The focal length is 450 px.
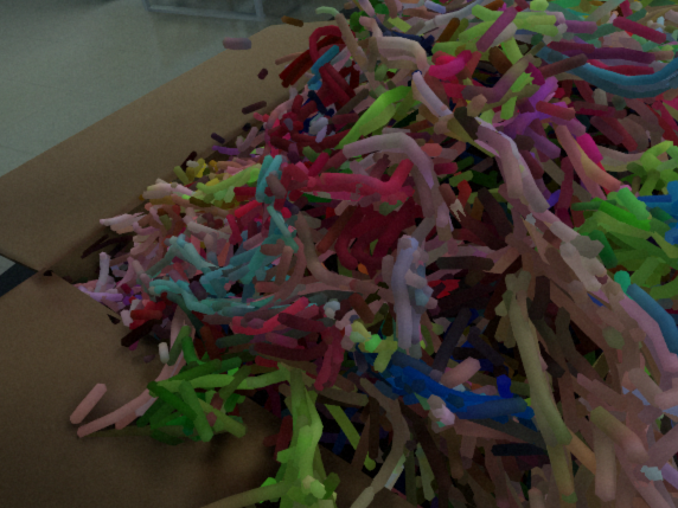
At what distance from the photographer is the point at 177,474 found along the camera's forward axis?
180 millimetres

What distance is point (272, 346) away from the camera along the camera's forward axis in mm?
187

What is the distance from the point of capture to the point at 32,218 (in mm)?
337

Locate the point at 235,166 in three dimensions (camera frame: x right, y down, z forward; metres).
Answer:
(-0.064, -0.054, 0.277)

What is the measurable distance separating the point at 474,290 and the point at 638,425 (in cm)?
7.2

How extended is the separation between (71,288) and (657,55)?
1.108 feet

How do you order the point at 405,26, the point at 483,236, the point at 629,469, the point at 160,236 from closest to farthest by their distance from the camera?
the point at 629,469 → the point at 483,236 → the point at 405,26 → the point at 160,236

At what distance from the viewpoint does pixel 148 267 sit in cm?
29.5

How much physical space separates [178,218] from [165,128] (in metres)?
0.213

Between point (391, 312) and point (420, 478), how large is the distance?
0.080 meters

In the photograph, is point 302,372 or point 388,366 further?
point 302,372

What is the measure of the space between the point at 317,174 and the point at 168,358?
105 mm

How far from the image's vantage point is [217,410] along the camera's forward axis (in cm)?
16.9

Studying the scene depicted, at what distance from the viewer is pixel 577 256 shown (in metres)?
0.144

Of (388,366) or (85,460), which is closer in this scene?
(388,366)

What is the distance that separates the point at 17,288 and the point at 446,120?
0.839ft

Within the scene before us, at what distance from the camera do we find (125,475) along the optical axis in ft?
0.592

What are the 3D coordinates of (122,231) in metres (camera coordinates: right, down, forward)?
(-0.148, -0.015, 0.307)

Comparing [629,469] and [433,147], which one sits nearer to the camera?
[629,469]

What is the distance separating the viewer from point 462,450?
16.6cm

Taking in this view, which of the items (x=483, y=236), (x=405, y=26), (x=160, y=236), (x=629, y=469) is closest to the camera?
(x=629, y=469)

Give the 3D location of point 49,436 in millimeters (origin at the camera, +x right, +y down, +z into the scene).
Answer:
(-126, 79, 194)

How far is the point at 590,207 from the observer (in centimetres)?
17.5
